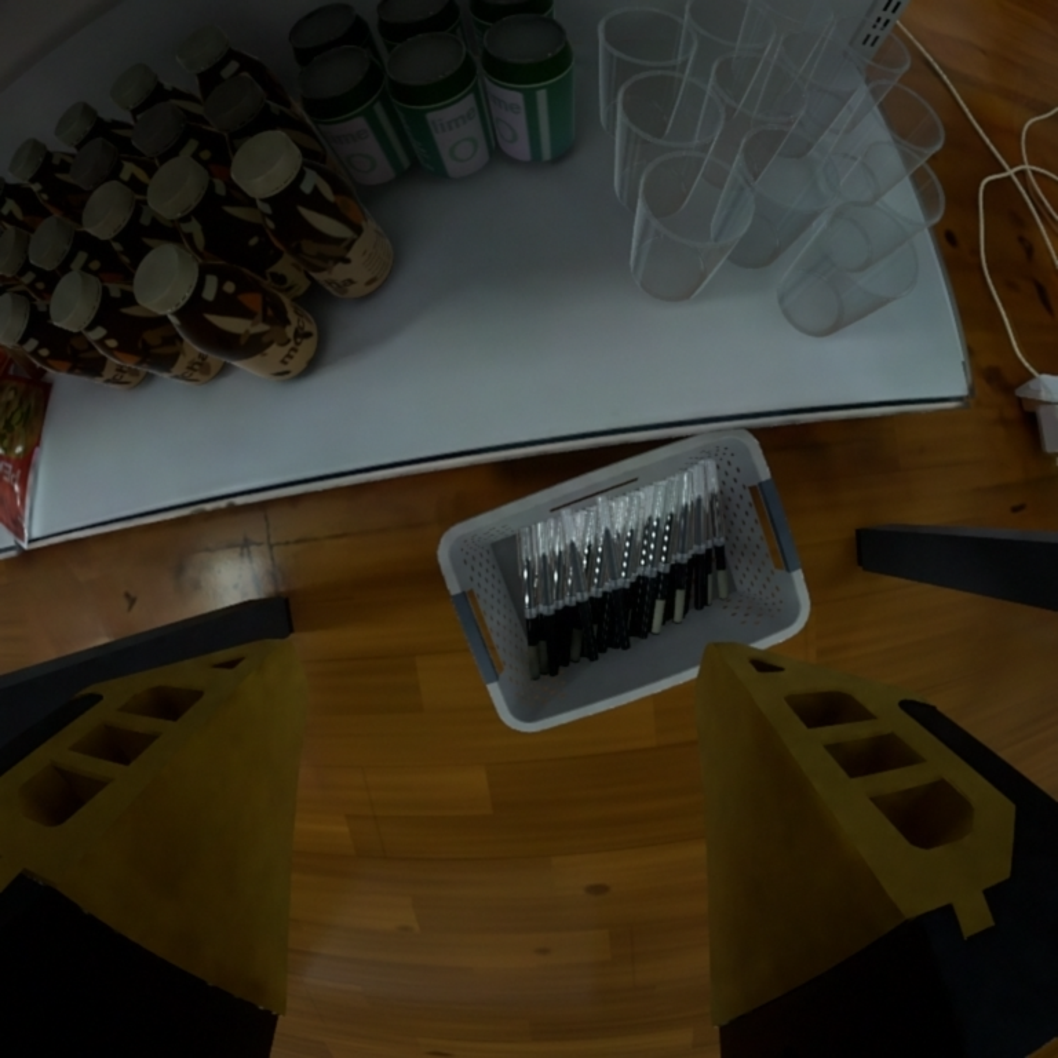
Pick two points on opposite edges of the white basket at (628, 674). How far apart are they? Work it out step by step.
Physical size ≈ 24.9 cm
Edges: (467, 640), (786, 520)
Size in pixels = √((786 - 467)² + (640 - 520)²) = 341 px
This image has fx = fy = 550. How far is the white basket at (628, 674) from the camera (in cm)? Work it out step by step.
Depth = focal length · physical size / size in pixels = 550 · 24.9 / 341 = 40.2 cm
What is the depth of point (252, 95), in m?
0.211
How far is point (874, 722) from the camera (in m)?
0.055
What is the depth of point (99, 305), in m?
0.238
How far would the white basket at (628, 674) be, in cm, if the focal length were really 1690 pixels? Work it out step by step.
Depth = focal length · physical size / size in pixels = 1690 · 24.9 / 341 = 123.4 cm
